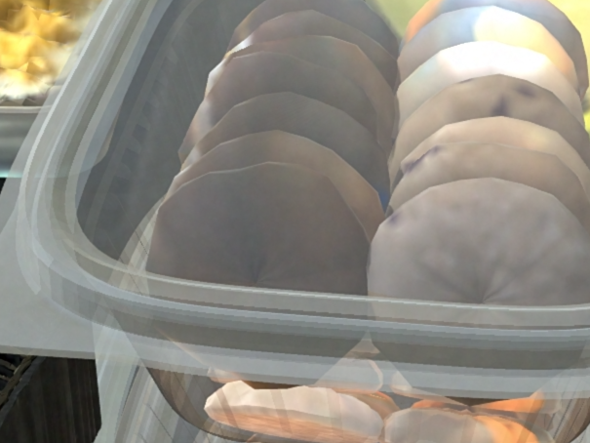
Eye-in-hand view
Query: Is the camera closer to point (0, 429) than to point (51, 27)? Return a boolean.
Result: True
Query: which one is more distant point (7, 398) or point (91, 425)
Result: Between point (7, 398) and point (91, 425), the more distant from the lens is point (91, 425).
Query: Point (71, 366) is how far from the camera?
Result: From where the picture was taken, point (71, 366) is about 17.5 cm away.
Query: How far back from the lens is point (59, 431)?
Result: The distance between the lens and point (59, 431) is 16.9 cm.
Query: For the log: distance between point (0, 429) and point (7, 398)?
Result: The segment joining point (0, 429) and point (7, 398) has a length of 0.7 cm.
